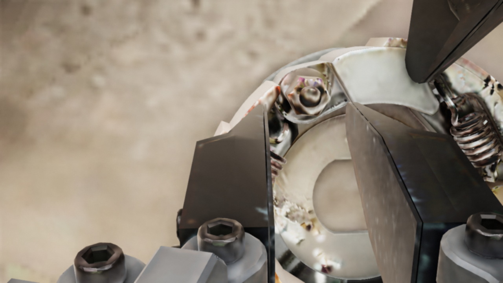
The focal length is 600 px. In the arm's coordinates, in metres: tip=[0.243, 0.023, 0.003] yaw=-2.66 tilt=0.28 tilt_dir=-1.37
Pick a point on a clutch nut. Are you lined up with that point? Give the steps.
Clutch nut: at (299, 98)
Going straight down, the gripper lands at: (287, 100)
Error right in the image ≈ 0.002 m
Error up in the image ≈ 0.001 m
Image right, in the arm's axes = (cos(yaw), sin(yaw)) = (cos(-2.66), sin(-2.66)) = (-0.886, -0.463)
Image up, in the arm's axes = (-sin(yaw), cos(yaw)) = (0.463, -0.886)
Move = error right * image right + error up * image up = 0.002 * (-0.886, -0.463) + 0.001 * (0.463, -0.886) = (-0.001, -0.002) m
New position = tip + move = (0.243, 0.023) + (-0.001, -0.002) = (0.242, 0.021) m
Length of the move = sqrt((-0.001)^2 + (-0.002)^2) = 0.002 m
Lined up (within 0.02 m)? 0.002 < 0.02, so yes
